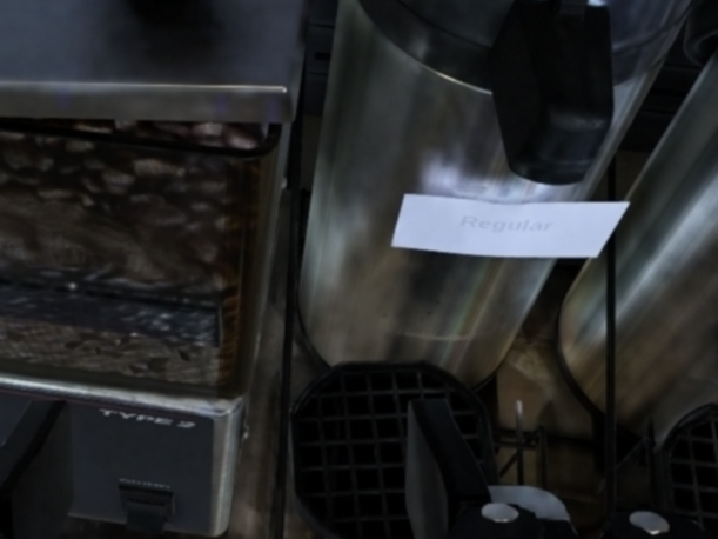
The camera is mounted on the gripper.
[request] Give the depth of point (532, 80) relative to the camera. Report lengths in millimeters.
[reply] 326 mm
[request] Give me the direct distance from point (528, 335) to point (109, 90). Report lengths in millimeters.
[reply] 526 mm
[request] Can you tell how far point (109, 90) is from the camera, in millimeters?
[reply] 182 mm
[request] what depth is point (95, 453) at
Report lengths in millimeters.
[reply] 369 mm
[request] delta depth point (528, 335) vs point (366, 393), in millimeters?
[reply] 158 mm
